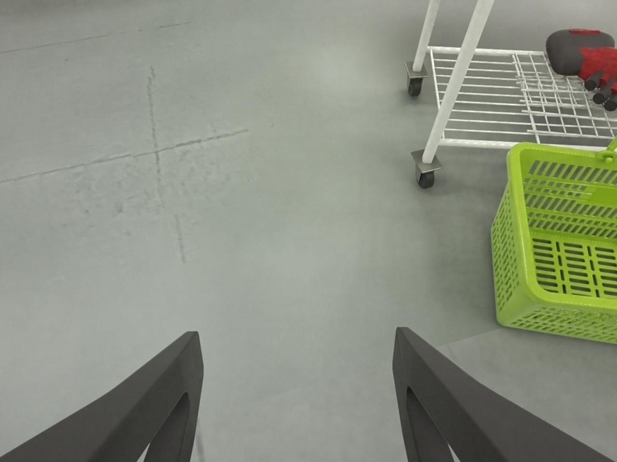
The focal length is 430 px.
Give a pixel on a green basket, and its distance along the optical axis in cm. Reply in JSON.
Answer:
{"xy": [520, 248], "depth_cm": 55.2}

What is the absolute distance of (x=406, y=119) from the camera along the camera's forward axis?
3.022ft

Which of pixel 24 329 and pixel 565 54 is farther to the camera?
pixel 565 54

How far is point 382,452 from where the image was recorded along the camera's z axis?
0.594 m

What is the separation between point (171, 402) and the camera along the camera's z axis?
8.7 centimetres

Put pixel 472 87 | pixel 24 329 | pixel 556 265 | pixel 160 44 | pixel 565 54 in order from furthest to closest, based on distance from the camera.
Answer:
pixel 160 44 → pixel 472 87 → pixel 565 54 → pixel 556 265 → pixel 24 329

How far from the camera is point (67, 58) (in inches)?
39.77

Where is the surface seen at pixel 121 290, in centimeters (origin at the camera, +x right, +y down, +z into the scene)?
(-30.6, 9.8, 71.2)

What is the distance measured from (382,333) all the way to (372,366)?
0.055 meters

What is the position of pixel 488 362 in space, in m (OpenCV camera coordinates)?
(0.272, 0.200, 0.658)

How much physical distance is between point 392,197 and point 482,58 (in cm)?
47.5

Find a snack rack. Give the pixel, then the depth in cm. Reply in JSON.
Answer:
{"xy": [417, 73], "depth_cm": 90.9}

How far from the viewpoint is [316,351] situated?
0.664 meters

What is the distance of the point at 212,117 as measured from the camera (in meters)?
0.918

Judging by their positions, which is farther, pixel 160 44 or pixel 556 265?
pixel 160 44

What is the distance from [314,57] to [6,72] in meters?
0.699

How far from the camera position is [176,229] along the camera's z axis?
77.4 centimetres

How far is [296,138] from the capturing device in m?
0.889

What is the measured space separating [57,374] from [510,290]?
26.47 inches
